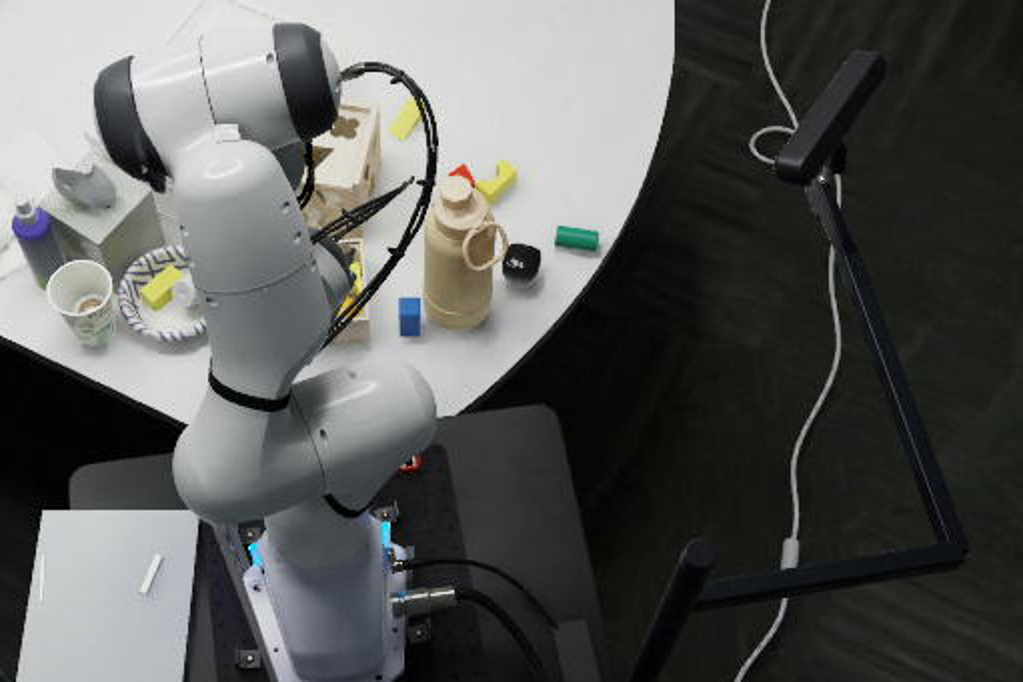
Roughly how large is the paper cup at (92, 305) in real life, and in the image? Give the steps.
Real span ≈ 11.7 cm
Edge pixels: (63, 266), (113, 332)
Span in pixels = √((113 − 63)² + (332 − 266)²) = 83 px
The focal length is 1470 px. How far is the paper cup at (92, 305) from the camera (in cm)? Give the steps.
Distance from the camera = focal length × real span / span in pixels = 1470 × 11.7 / 83 = 207.2 cm
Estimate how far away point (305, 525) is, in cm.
146.6
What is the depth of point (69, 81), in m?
2.261
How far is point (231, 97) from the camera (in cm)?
124.7
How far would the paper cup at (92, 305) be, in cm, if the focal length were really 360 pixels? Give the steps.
Distance from the camera = focal length × real span / span in pixels = 360 × 11.7 / 83 = 50.7 cm
